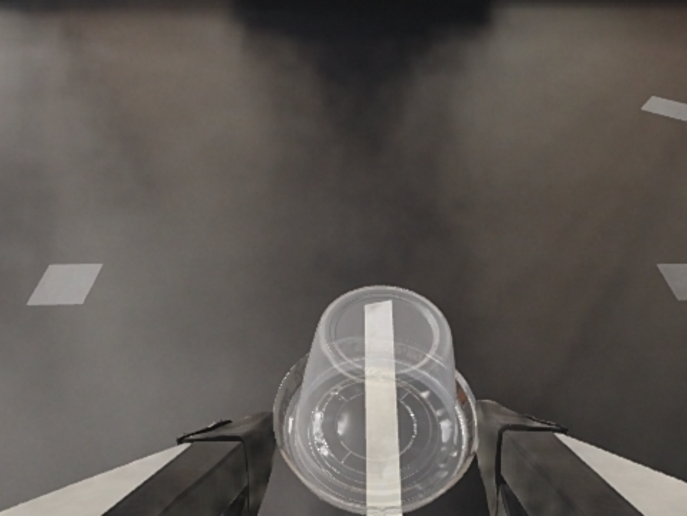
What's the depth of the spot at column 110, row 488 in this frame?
10.5 cm
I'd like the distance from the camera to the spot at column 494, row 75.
36.3 cm
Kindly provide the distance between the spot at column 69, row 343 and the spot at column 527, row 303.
14.9 cm
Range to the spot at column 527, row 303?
22.2 cm
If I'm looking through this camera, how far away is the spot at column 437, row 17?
43.5 cm
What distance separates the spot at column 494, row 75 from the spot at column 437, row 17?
9.4 cm
